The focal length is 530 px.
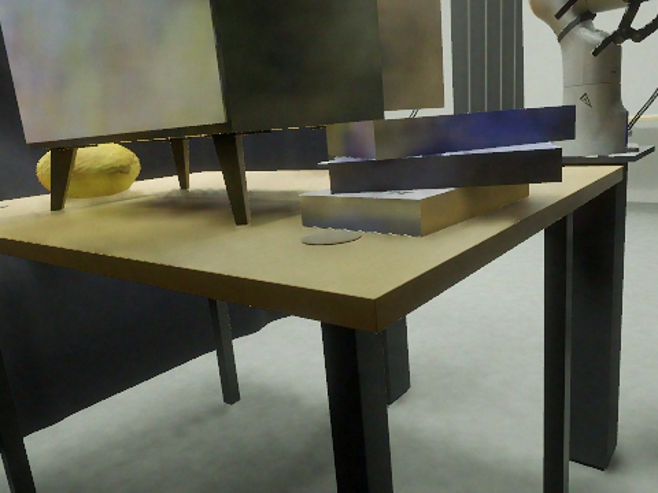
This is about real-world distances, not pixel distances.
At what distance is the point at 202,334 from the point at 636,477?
153.3cm

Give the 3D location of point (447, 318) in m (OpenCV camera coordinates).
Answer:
(0.516, 0.312, 2.255)

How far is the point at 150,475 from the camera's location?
4.585 ft

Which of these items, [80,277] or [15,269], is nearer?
[15,269]

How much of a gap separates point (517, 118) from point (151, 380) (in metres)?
1.734

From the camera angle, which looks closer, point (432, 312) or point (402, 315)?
point (402, 315)

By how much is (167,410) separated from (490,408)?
1015 mm

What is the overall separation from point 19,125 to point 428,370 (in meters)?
1.495

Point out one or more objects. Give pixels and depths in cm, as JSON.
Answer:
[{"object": "book", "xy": [348, 171], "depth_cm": 57.1}]

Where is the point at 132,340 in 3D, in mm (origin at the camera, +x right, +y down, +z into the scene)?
(-688, 330, 1884)

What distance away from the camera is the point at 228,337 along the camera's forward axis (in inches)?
66.14

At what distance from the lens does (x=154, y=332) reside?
1.946 m

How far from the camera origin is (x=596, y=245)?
111.0 cm

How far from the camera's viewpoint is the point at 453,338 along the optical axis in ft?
6.697

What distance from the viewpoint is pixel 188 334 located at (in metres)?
2.056

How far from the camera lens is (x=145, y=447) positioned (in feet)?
5.022

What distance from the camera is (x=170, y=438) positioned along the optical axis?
1.559 m

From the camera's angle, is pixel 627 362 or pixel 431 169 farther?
pixel 627 362
